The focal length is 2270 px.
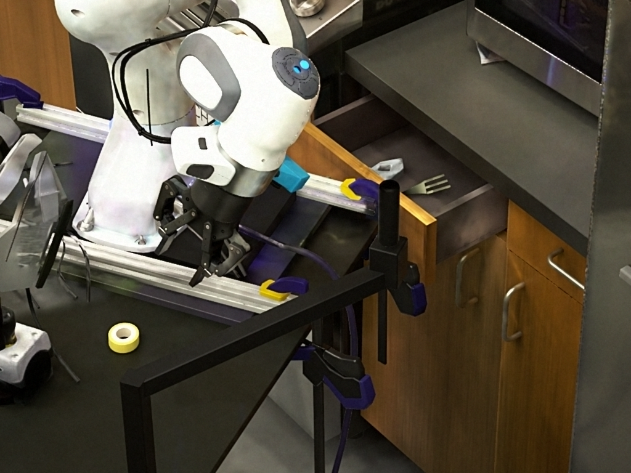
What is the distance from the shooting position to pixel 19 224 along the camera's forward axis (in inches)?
105.66

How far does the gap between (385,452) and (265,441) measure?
21.2 centimetres

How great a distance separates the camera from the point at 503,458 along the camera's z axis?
3517 millimetres

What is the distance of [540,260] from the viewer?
3.21 meters

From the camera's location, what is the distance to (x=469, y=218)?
3.22 meters

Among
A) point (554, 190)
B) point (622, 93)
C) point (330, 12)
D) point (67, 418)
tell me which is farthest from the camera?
point (330, 12)

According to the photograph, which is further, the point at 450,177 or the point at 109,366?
the point at 450,177

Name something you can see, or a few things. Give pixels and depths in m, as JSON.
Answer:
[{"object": "utensil", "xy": [419, 188], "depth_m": 3.334}]

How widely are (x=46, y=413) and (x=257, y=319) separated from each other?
1.424ft

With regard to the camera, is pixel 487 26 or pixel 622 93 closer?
pixel 622 93

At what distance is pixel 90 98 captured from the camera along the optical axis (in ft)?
13.39

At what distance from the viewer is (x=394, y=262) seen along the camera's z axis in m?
2.60

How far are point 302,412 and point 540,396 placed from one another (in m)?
0.64

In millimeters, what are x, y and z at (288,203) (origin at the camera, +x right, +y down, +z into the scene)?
(-38, -46, 3148)

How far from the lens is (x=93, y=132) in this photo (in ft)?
10.77

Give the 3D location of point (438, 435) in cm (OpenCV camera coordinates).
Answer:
(19.9, 32.2, 366.5)

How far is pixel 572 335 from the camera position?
3219 mm

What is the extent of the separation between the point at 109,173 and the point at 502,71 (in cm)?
63.4
